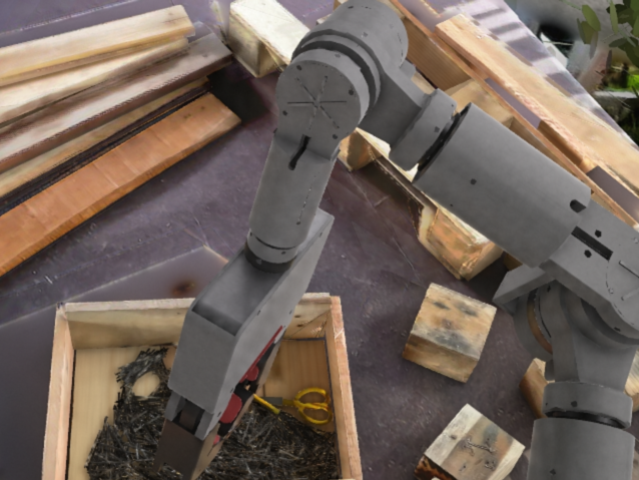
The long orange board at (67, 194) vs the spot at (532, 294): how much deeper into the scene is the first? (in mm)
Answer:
557 millimetres
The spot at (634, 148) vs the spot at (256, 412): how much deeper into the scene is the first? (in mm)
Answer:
270 millimetres
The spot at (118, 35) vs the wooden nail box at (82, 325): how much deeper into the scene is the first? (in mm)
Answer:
361 millimetres
